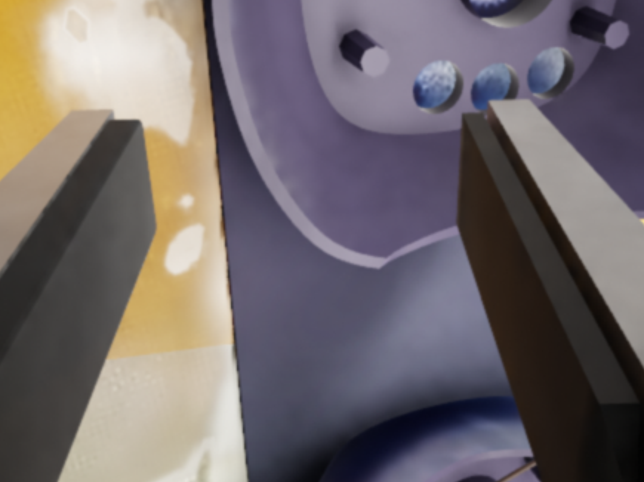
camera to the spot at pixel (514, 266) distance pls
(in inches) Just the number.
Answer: 2.3
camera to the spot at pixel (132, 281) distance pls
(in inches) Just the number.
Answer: 2.9
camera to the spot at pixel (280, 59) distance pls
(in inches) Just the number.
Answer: 5.7
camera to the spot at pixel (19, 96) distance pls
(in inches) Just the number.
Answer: 5.9
